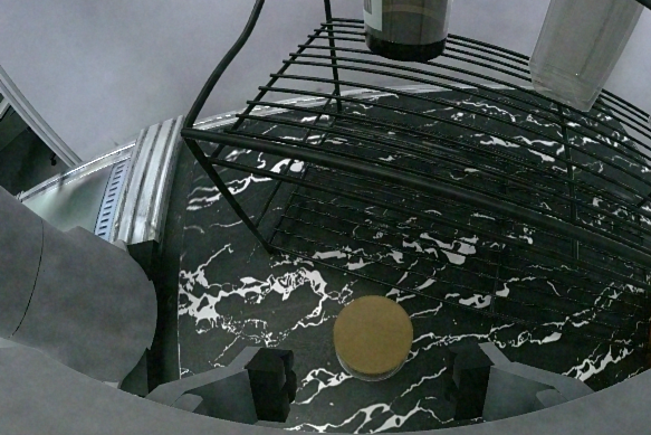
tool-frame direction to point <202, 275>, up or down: down
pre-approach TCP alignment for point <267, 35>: left by 13.1 cm, up by 28.4 cm
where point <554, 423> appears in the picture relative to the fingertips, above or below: below
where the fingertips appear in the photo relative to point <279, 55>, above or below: below
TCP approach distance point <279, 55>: 27.4 cm
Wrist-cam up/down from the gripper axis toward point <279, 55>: up
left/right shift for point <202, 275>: left by 17.0 cm
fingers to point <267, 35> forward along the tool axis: 24.2 cm
